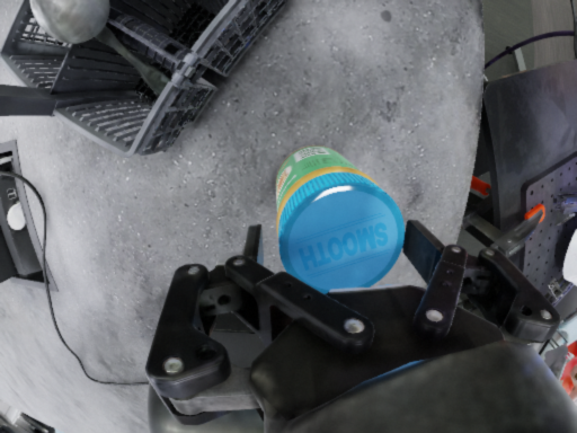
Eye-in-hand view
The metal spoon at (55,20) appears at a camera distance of 7.9 centimetres.
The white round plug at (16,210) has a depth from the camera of 26.4 centimetres.
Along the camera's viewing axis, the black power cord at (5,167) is 23.9 centimetres out.
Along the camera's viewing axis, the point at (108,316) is 32.7 centimetres out.
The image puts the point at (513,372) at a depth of 3.0 centimetres.
